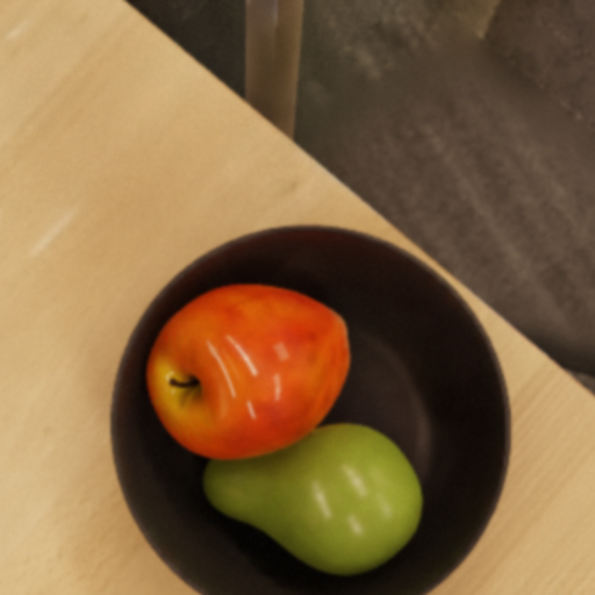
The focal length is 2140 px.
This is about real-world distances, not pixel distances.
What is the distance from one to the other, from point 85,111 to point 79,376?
0.12 m

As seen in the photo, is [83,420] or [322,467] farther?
[83,420]

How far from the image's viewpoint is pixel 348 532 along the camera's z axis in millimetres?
899

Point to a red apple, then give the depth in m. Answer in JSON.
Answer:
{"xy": [222, 362], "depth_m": 0.885}

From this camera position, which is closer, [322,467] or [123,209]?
[322,467]

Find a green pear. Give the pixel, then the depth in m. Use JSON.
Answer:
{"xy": [323, 483], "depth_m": 0.900}

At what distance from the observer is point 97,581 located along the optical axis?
96.1cm

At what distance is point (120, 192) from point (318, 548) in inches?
7.69

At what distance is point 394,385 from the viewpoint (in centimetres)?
96.7

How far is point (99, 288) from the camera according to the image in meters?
0.98

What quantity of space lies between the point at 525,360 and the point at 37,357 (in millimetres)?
222

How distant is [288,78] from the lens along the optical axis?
1.59m

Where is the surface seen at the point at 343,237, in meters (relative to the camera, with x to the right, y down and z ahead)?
(0.020, -0.026, 0.919)

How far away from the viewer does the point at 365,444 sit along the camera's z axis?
0.91 m

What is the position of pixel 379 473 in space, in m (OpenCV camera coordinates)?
(0.035, 0.074, 0.904)

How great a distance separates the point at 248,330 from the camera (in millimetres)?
891

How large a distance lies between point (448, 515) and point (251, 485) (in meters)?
0.09

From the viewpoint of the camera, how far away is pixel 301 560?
952mm
